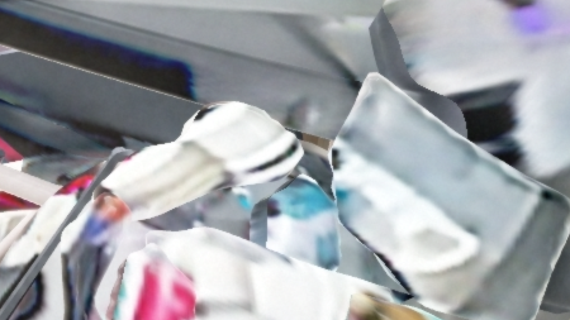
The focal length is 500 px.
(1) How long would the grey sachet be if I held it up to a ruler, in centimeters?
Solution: 8.6
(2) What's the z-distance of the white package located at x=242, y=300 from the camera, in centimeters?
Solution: 13.7
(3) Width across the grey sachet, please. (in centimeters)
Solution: 5.3
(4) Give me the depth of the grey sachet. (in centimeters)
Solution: 15.5
